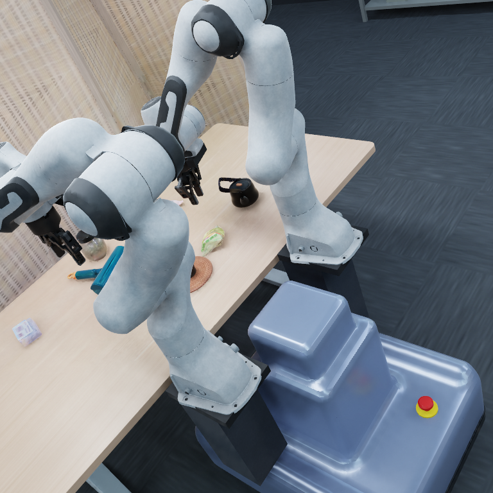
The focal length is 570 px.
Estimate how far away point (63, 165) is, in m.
0.914
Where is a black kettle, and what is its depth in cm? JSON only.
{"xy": [252, 195], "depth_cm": 186.6}
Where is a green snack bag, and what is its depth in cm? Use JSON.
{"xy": [215, 238], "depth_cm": 175.3}
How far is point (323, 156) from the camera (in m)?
1.963
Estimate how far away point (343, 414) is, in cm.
145.2
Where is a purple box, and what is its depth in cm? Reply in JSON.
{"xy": [29, 334], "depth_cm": 172.7}
